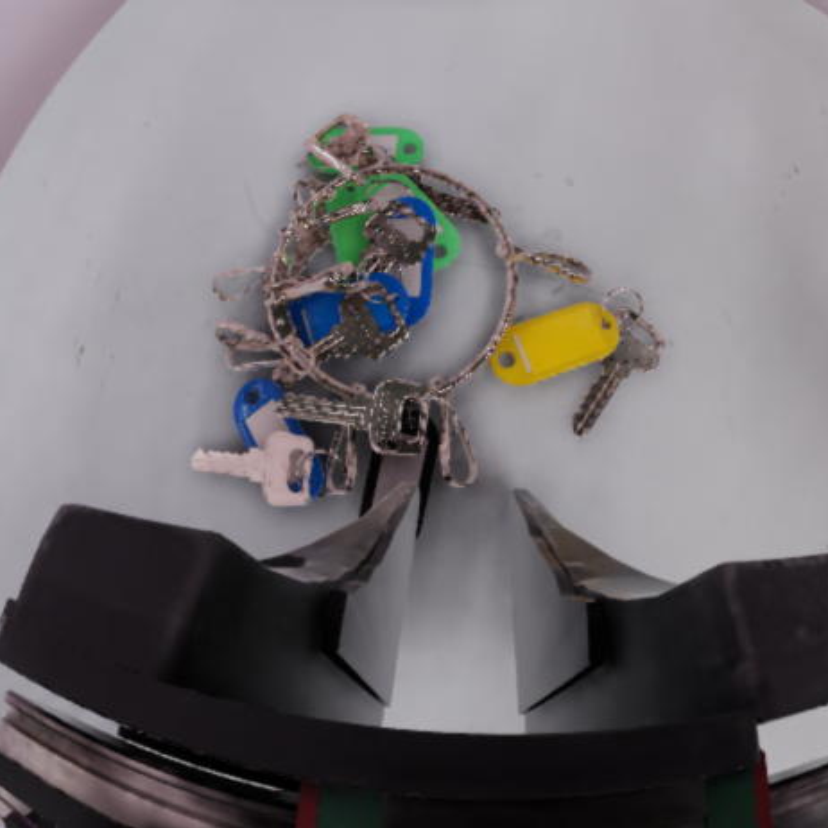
Projected onto the approach axis, the distance from the fingertips to the metal keyring at (282, 314) comes to 4 cm.
Seen from the wrist camera, the metal keyring at (282, 314) is offset from the fingertips by 6 cm to the left.
The distance from the fingertips to pixel (366, 140) is 14 cm.
Measured from the fingertips, pixel (588, 131) is 16 cm away.
